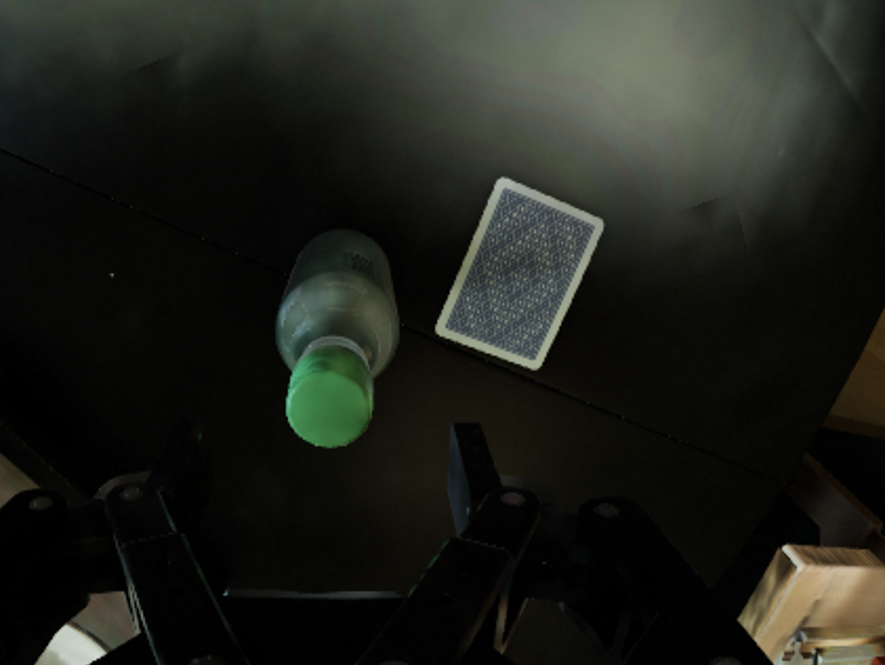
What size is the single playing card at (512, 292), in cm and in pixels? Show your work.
True size ≈ 8.9 cm
Edges: (487, 353), (552, 198)
Size in the image = √((552 - 487)² + (353 - 198)²) = 168 px
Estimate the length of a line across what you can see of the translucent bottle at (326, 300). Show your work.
True size ≈ 4.3 cm
Edges: (282, 296), (397, 308)
Size in the image = √((397 - 282)² + (308 - 296)²) = 116 px
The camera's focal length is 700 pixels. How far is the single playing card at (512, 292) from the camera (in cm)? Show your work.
Depth = focal length × true size / size in the image = 700 × 8.9 / 168 = 37.1 cm
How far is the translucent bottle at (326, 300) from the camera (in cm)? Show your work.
Depth = focal length × true size / size in the image = 700 × 4.3 / 116 = 25.9 cm
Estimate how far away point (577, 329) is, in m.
0.367
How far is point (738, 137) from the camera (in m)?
0.341
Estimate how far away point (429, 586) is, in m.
0.101
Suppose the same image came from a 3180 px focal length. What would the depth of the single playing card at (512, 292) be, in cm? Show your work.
Depth = focal length × true size / size in the image = 3180 × 8.9 / 168 = 168.5 cm
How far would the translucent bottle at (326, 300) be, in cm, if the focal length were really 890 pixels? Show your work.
Depth = focal length × true size / size in the image = 890 × 4.3 / 116 = 33.0 cm
